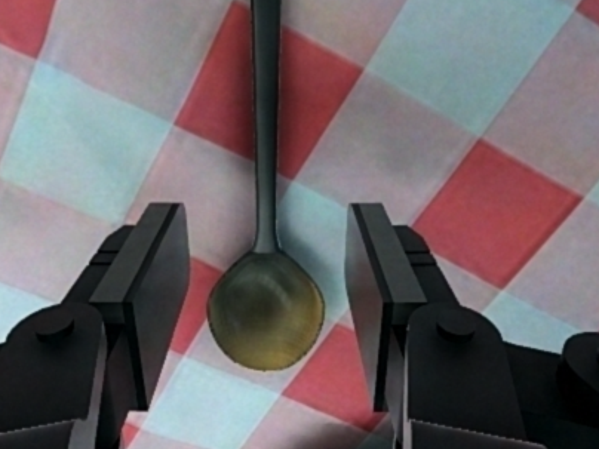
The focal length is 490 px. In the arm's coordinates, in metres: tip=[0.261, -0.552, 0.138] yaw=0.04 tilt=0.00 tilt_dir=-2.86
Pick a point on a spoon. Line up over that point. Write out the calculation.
Spoon: pixel (286, 308)
Spot straight below the gripper: (271, 180)
Gap right in the image ≈ 0.004 m
Gap up in the image ≈ -0.048 m
Image right, in the arm's axes = (cos(yaw), sin(yaw)) = (cos(0.04), sin(0.04)) = (0.999, 0.040)
Image up, in the arm's axes = (-sin(yaw), cos(yaw)) = (-0.040, 0.999)
Move = gap right × image right + gap up × image up = 0.004 × (0.999, 0.040) + (-0.048) × (-0.040, 0.999) = (0.006, -0.048) m
Target = tip + move = (0.261, -0.552) + (0.006, -0.048) = (0.267, -0.600) m
Distance to move = √(0.006² + (-0.048)²) = 0.048 m
Lined up before moving (within 0.02 m)? 0.048 ≥ 0.02, so no
